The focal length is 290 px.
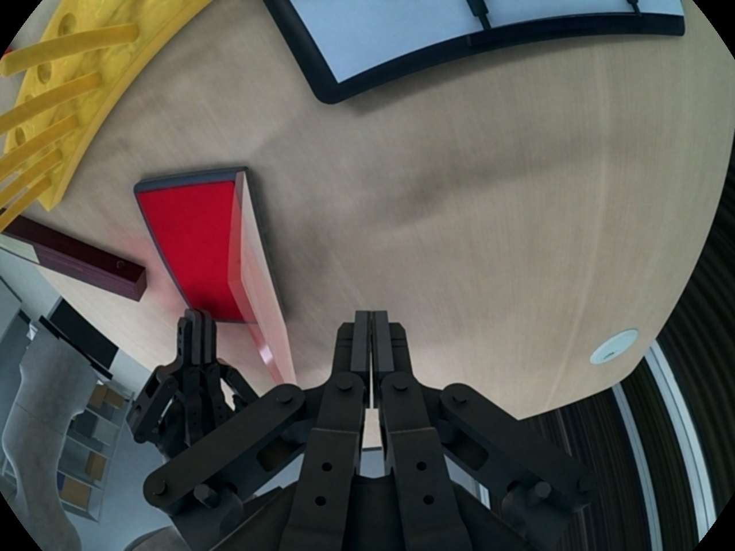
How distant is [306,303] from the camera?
208 millimetres

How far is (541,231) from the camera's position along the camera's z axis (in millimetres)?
162

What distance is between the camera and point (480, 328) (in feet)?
0.755

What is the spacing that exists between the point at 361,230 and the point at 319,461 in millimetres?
126

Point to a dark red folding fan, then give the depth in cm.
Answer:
[74,263], 15.5 cm

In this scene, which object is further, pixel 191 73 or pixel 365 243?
pixel 365 243

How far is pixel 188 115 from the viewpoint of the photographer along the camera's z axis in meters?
0.113

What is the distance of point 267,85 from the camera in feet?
0.353

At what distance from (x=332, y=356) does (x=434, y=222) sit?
0.519 ft

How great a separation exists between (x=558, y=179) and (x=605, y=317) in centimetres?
18.9

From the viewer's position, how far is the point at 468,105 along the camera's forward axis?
4.50 inches

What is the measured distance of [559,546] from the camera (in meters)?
0.571

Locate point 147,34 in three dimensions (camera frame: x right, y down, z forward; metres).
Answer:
(-0.093, -0.102, 0.068)

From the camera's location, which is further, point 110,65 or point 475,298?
point 475,298

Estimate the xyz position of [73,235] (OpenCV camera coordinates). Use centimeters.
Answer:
(-24.9, -3.4, 15.7)

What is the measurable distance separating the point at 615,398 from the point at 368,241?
4.229 ft

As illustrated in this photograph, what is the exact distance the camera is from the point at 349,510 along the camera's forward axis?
0.053m

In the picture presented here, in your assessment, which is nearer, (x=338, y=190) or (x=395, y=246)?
(x=338, y=190)
